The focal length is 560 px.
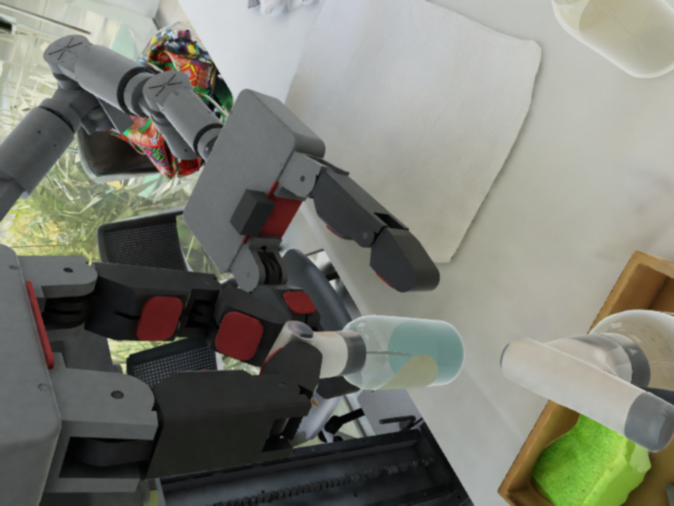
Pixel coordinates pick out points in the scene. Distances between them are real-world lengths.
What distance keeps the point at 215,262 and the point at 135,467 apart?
0.358m

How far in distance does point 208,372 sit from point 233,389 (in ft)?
0.060

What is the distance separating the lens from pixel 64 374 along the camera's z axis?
0.262 meters

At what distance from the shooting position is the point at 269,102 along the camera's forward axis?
0.588 meters

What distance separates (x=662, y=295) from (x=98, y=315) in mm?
420

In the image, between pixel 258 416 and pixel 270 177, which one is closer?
pixel 258 416

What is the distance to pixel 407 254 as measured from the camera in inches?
18.02

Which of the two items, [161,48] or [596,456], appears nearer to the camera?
[596,456]

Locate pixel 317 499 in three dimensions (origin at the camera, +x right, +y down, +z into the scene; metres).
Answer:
(-0.033, 0.415, 0.936)

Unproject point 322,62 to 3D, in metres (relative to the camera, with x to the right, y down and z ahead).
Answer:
(-0.021, -0.281, 0.823)

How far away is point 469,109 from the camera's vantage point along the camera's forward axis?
1.991 feet

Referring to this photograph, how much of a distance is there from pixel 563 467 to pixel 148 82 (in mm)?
651

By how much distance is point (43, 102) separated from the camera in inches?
33.92

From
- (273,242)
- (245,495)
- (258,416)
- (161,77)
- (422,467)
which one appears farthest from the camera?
(422,467)

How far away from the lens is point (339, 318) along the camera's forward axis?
1433 mm

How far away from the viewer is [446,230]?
2.022 feet

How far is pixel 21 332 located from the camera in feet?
0.901
